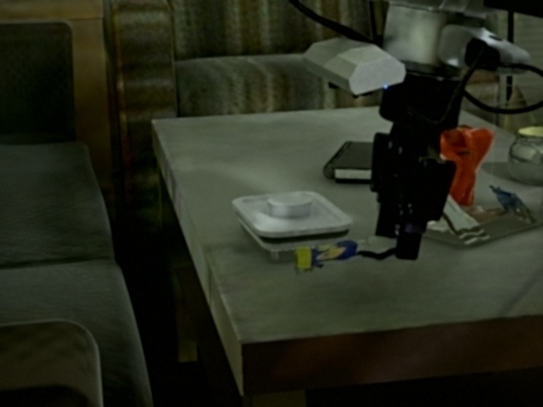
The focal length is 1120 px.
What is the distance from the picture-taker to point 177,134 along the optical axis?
1871mm

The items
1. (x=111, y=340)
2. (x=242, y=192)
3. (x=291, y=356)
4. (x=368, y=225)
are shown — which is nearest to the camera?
(x=291, y=356)

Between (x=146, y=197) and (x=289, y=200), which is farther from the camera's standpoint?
(x=146, y=197)

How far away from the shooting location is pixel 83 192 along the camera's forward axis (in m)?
1.746

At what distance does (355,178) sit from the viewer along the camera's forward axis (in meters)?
1.487

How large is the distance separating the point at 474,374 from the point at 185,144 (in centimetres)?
59.0

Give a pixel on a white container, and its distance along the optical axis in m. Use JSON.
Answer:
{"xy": [311, 226], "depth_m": 1.160}

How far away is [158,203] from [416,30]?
1.439 metres

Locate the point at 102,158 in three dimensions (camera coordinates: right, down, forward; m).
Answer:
(-0.355, -0.094, 2.361)

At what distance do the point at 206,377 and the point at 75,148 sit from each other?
1.593ft

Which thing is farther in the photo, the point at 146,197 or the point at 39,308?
the point at 146,197

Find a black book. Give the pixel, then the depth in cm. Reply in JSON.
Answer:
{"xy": [353, 170], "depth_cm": 148.5}

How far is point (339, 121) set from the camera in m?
1.945

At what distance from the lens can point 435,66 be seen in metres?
0.999

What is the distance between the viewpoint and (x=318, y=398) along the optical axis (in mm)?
1458

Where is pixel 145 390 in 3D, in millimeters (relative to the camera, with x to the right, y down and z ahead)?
(-113, 167, 1003)

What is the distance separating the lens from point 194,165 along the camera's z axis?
1632mm

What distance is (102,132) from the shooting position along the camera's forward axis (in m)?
2.348

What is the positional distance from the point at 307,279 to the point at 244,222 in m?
0.150
